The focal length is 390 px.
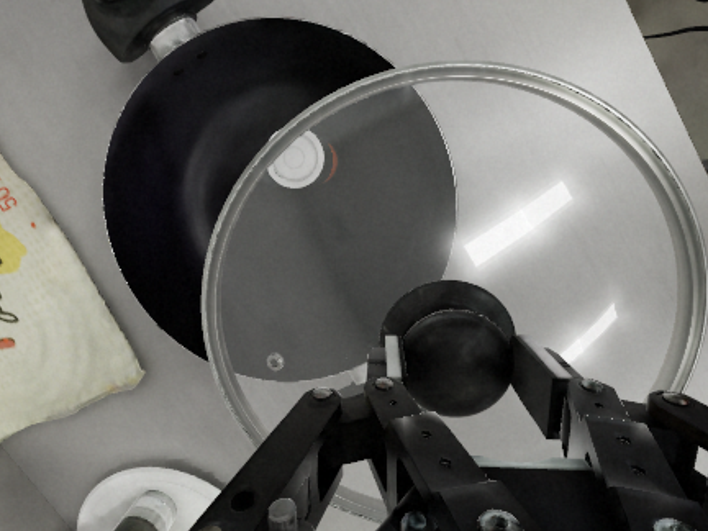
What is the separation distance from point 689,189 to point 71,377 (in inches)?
24.77

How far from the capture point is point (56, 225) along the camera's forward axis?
37.5 centimetres

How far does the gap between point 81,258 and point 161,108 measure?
0.672 feet

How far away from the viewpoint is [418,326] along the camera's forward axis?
0.152 metres

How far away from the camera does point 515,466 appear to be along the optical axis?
0.086 m

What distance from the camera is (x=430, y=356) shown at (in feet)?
0.484

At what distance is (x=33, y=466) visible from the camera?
451 mm

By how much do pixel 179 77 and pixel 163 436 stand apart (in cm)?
37.5

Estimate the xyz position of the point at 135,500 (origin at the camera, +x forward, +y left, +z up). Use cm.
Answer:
(44.8, 26.0, -27.9)

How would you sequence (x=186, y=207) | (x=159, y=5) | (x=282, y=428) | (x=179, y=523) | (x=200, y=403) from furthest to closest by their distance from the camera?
(x=179, y=523), (x=200, y=403), (x=186, y=207), (x=159, y=5), (x=282, y=428)

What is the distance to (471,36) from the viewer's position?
1.052ft

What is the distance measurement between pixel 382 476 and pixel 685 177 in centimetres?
37.7

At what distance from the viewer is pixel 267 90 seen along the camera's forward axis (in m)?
0.334

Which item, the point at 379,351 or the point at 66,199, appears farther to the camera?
the point at 66,199

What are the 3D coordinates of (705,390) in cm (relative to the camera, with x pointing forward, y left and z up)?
(37.3, -32.9, -11.8)

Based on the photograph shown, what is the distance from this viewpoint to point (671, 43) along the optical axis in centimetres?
110.8

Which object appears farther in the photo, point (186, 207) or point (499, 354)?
point (186, 207)
